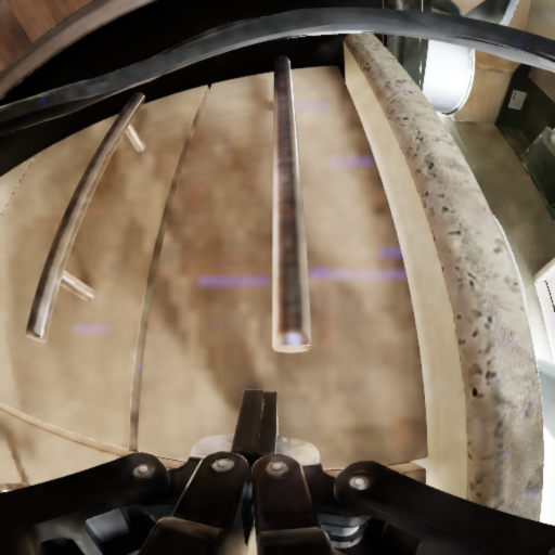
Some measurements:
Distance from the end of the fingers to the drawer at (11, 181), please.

Approx. 0.450 metres.

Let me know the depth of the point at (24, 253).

Approx. 0.184 metres.

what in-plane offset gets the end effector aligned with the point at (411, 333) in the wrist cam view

0.063 metres right, 0.026 metres up.

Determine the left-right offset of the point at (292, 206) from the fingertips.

0.012 metres right.

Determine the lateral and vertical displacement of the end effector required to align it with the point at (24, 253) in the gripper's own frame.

0.216 metres left, 0.063 metres up.

